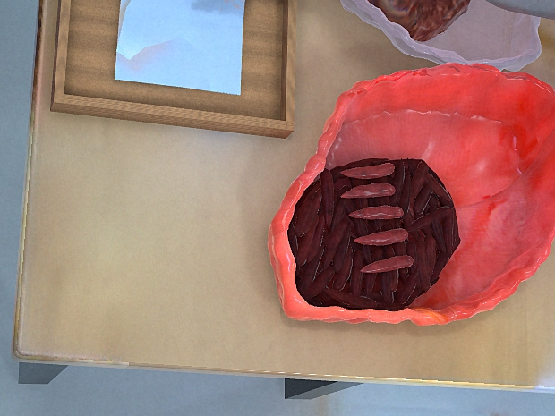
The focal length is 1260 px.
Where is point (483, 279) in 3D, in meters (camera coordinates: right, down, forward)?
(0.188, 0.065, 1.151)

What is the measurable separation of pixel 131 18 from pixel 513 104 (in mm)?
362

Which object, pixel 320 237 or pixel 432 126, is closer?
pixel 320 237

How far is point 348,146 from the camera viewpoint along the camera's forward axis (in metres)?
1.145

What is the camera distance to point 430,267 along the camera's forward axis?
111.5cm

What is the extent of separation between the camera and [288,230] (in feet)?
3.560

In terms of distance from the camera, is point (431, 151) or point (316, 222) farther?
point (431, 151)

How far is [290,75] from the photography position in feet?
3.678

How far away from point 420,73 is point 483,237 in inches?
6.46

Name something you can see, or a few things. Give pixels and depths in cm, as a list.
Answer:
- red container [499, 172]: 118.4 cm
- wooden tray wall [115, 105]: 106.7 cm
- dried red chili [383, 190]: 111.0 cm

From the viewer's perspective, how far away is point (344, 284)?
1.088m

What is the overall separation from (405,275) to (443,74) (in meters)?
0.185

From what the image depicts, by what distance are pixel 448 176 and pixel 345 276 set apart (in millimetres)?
154

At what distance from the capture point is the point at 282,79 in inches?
44.58

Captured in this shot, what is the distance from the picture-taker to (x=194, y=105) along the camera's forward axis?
110.6cm

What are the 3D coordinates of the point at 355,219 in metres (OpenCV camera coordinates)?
(0.069, 0.010, 1.105)

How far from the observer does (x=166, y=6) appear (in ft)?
3.655
